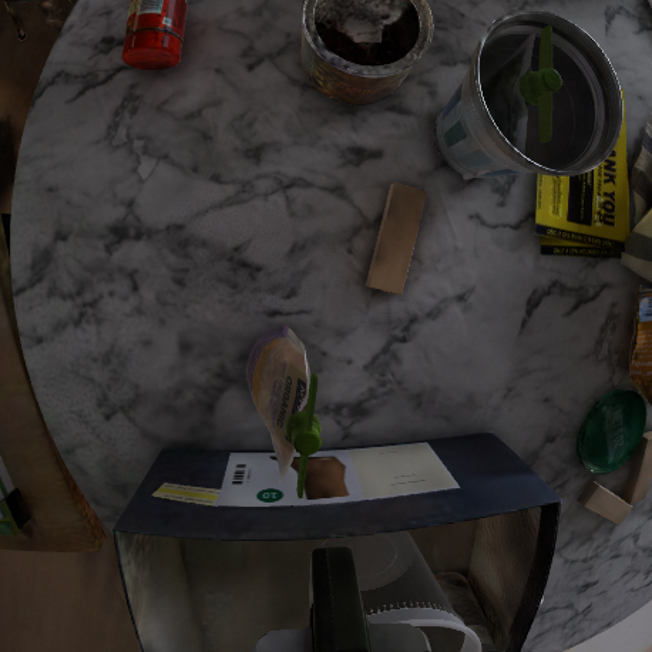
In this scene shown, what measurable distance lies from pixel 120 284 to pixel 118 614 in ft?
4.969

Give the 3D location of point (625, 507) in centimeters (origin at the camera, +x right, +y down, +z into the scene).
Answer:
(31.3, 20.1, 36.7)

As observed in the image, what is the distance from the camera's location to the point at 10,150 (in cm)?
93.3

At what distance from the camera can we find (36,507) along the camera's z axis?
0.367 meters

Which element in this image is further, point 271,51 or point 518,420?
point 518,420

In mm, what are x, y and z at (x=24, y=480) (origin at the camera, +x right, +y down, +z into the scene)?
(-299, 170, 361)

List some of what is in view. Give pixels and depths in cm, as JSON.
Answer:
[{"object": "open can", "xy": [346, 63], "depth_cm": 23.4}]

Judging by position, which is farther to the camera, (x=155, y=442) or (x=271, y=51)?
(x=155, y=442)

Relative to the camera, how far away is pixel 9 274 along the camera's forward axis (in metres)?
0.343

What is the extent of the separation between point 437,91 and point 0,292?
0.416 metres

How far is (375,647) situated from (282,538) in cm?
15.9

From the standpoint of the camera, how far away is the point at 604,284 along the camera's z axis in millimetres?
336

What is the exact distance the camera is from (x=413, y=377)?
0.335 m

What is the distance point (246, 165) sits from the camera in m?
0.298

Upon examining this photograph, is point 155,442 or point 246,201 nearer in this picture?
point 246,201

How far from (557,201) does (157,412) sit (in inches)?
14.18

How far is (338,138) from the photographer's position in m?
0.299

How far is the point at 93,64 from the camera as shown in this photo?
272 millimetres
